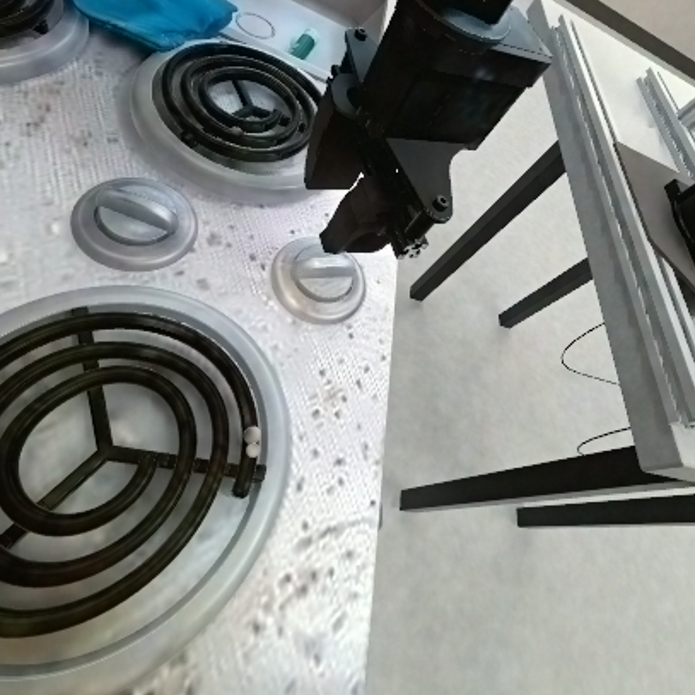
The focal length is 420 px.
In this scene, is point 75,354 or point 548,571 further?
point 548,571

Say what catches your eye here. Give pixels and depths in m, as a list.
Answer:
- stove knob [330,272]: 0.218 m

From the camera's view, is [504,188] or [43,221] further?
[504,188]

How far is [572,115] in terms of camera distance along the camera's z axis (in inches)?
12.90

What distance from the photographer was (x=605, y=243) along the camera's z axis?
0.903 ft

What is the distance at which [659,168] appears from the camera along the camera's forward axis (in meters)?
0.289

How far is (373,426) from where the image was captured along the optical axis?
0.216 metres

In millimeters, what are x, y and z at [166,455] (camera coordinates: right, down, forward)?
(-65, 36, 170)

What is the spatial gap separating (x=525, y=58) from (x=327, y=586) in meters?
0.207

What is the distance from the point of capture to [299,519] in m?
0.192

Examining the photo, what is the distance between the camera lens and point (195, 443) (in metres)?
0.170

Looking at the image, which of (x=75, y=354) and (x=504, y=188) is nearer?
(x=75, y=354)

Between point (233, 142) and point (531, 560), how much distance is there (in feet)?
3.159

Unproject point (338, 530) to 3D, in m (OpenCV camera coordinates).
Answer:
(-0.002, 0.073, 0.196)

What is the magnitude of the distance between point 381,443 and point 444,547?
72.8 centimetres

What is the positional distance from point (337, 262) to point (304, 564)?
13.3cm

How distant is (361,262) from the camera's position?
24.7 cm

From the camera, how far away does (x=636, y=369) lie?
242mm
